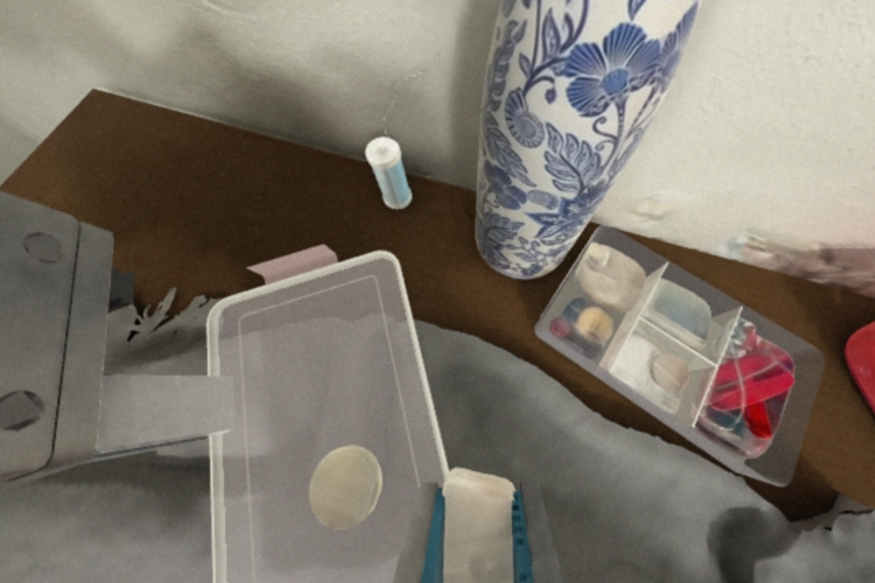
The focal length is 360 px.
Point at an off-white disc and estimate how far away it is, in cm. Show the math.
Pixel: (331, 485)
Opposite edges: (310, 487), (380, 487)
Size in pixels = 380 - 310 = 70 px
Physical size ≈ 2.8 cm
Distance = focal length * physical size / size in pixels = 360 * 2.8 / 70 = 14.4 cm
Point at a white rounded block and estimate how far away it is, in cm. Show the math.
Pixel: (478, 557)
Opposite edges: (445, 531), (511, 531)
Size in pixels = 511 - 445 = 66 px
Physical size ≈ 2.0 cm
Distance = focal length * physical size / size in pixels = 360 * 2.0 / 66 = 10.9 cm
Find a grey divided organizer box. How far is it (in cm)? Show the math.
Pixel: (655, 268)
Opposite edges: (655, 416), (727, 295)
Size in pixels = sqrt((727 - 655)^2 + (416 - 295)^2) = 141 px
Physical size ≈ 9.6 cm
Distance = focal length * physical size / size in pixels = 360 * 9.6 / 141 = 24.5 cm
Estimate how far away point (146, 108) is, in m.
0.323
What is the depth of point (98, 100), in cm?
32.4
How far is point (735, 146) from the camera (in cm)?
20.6
